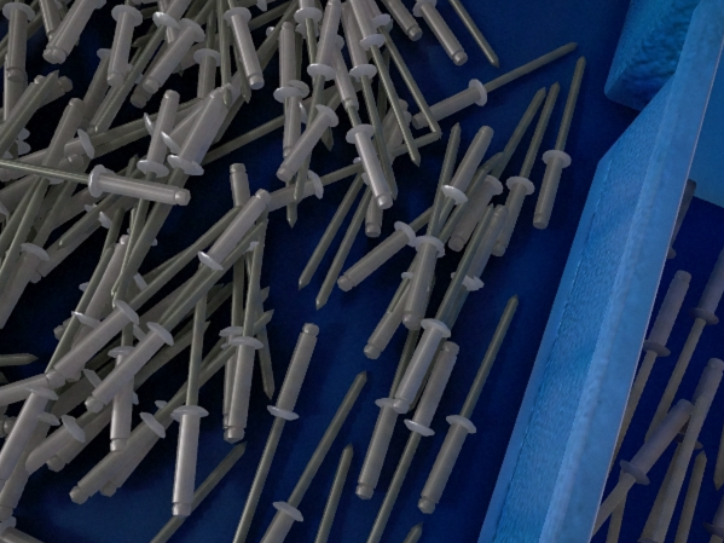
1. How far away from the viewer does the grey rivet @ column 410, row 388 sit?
12.8 centimetres.
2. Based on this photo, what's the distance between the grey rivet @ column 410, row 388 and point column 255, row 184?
5.4 centimetres.
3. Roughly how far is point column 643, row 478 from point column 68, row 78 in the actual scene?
14.0 centimetres.
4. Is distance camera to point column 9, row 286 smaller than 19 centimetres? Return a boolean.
True
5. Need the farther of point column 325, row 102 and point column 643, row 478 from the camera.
Point column 325, row 102.
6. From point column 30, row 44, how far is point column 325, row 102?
6.5 centimetres.
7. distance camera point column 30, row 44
15.7 centimetres.
